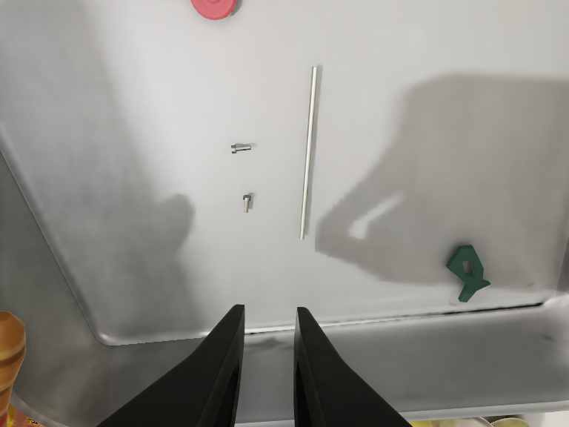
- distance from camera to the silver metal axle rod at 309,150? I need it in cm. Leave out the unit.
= 12.6
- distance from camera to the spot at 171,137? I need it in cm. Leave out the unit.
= 12.9
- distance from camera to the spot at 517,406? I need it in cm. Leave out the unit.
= 13.7
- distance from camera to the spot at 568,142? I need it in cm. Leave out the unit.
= 12.6
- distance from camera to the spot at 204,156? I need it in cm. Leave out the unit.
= 13.2
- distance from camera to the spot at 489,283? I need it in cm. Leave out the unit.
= 14.9
